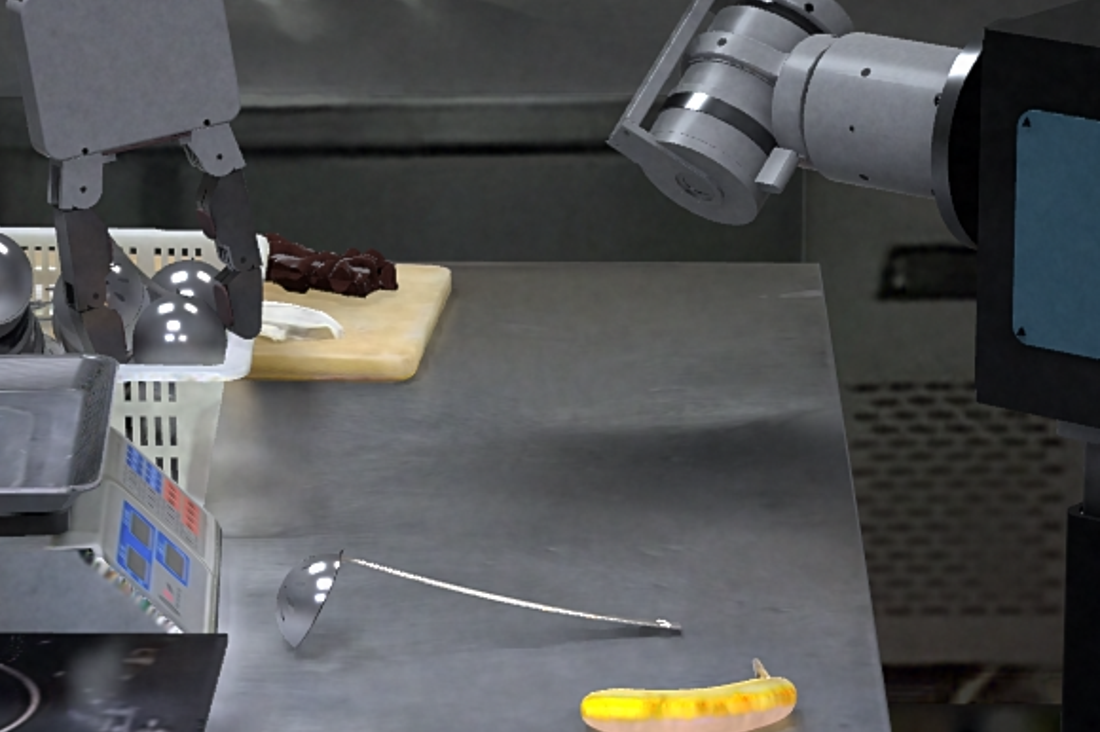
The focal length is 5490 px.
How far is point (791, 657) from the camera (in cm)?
377.6
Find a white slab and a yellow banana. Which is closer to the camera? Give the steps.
White slab: pixel (308, 325), depth ≈ 449.1 cm
Yellow banana: pixel (744, 710), depth ≈ 360.7 cm
Depths: 360.7 < 449.1
Closer: yellow banana
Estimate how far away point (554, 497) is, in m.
4.137
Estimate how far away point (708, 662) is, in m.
3.766
